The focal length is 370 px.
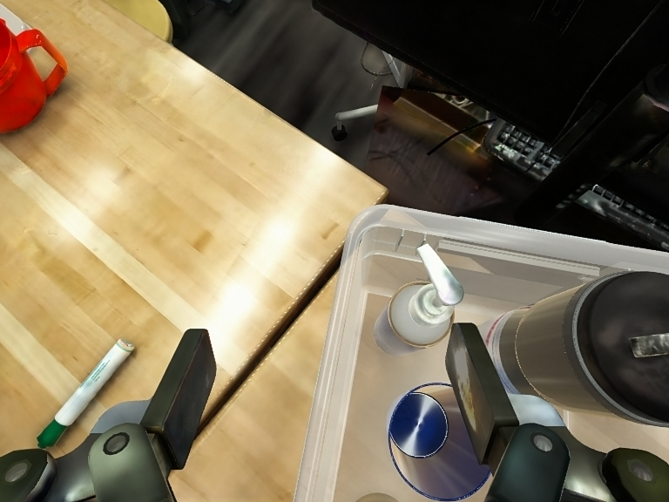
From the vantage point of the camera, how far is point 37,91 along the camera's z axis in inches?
18.95

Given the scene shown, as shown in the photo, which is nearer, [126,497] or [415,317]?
[126,497]

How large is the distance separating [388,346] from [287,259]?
16.0 cm

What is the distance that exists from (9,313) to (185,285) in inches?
7.81

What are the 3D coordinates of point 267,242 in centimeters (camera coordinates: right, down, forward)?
(-7.9, -1.0, 43.8)

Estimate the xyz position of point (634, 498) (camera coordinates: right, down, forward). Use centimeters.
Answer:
(6.1, 5.0, 7.5)

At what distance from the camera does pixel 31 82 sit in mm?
466

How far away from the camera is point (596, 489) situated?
8.1cm

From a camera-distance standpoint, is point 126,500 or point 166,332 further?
point 166,332

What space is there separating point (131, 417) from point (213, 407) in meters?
0.326

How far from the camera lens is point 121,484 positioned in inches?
3.05

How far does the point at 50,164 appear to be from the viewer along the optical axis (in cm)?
47.6

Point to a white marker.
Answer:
[98, 376]

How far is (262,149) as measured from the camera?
479mm

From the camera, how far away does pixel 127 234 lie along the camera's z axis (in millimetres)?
444

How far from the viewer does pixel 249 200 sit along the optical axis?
456mm

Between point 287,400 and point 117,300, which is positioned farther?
point 117,300

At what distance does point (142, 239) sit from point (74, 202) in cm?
10.5
